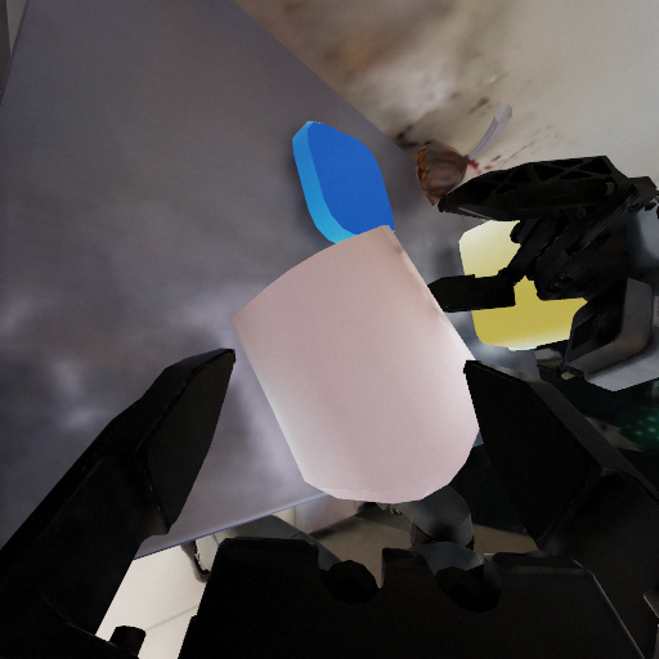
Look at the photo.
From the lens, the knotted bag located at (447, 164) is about 0.372 m away.
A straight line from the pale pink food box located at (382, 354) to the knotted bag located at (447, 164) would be 0.347 m long.
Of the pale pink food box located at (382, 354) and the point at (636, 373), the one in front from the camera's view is the pale pink food box located at (382, 354).
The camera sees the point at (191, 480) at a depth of 0.078 m.
